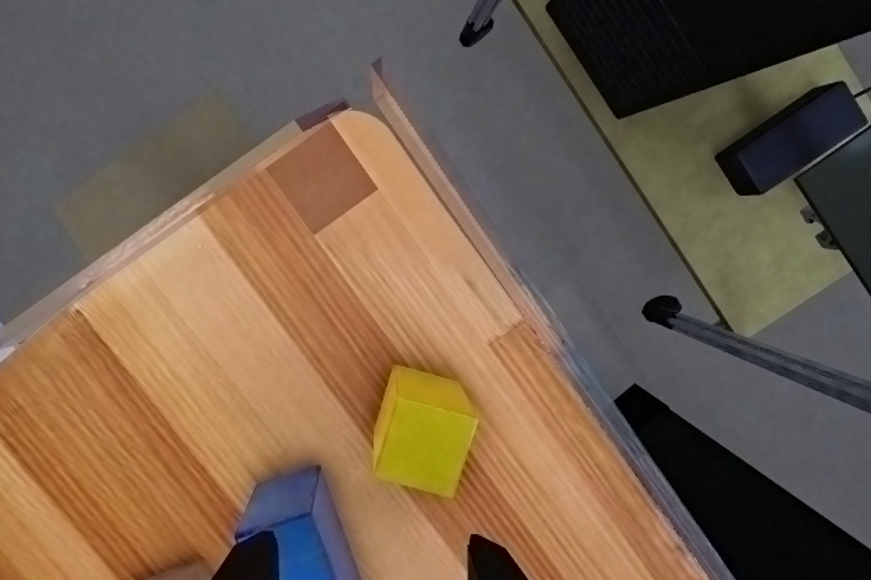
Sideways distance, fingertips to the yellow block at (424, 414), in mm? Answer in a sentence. The lateral move that lines the hand up with the yellow block at (424, 414) is 17 millimetres to the right.
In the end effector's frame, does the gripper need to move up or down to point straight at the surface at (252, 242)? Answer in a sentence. For pointing at the surface at (252, 242), the required vertical shift in the tool frame is up.
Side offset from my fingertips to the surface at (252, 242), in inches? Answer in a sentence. I need to move sideways to line up with the surface at (252, 242), and the move is 1.8 inches to the left.
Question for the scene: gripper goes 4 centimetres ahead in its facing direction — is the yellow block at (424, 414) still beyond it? no
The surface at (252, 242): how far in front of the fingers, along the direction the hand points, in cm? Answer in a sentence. The surface at (252, 242) lies ahead of the gripper tips, along the gripper axis, by 5.3 centimetres.
